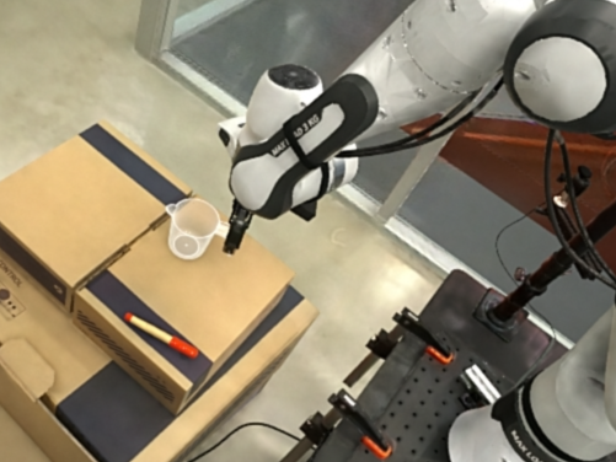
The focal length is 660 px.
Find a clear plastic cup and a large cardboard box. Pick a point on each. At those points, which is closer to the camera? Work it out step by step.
Clear plastic cup: pixel (189, 214), depth: about 117.9 cm
Large cardboard box: pixel (82, 426), depth: about 107.0 cm
Comparison: 107.0 < 117.9
Closer to the camera: large cardboard box
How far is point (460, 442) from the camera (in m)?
0.89
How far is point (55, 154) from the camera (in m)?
1.24
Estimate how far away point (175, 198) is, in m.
1.25
